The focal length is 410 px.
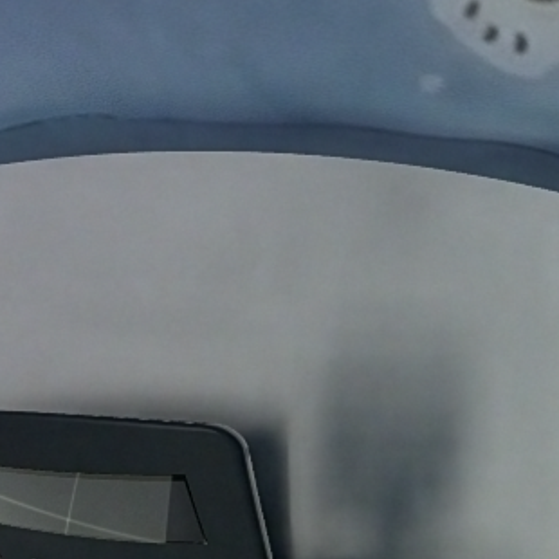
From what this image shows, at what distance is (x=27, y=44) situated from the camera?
123 millimetres

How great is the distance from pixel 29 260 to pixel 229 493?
0.381 feet

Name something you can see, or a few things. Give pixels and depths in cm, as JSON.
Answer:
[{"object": "black calculator", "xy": [54, 514], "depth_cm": 7.5}]

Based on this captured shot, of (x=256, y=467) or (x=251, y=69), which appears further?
(x=251, y=69)

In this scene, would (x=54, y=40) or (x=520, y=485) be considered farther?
(x=54, y=40)

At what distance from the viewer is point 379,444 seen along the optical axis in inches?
4.14

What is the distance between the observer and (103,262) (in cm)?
13.1

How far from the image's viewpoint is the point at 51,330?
12.5 centimetres

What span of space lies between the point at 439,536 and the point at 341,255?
9.0cm

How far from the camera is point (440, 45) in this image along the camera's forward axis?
4.25 inches

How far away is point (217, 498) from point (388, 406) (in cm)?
5.7

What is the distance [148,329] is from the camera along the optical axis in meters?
0.122

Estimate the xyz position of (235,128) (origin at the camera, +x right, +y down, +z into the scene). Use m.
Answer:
(-0.022, -0.071, 0.183)

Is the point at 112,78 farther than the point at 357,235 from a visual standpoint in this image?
Yes

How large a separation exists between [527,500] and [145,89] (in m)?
0.220

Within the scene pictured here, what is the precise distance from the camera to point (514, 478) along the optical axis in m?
0.097

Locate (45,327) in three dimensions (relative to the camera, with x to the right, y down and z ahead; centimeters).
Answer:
(-8.2, 1.5, 12.6)

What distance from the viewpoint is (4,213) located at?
14.3cm
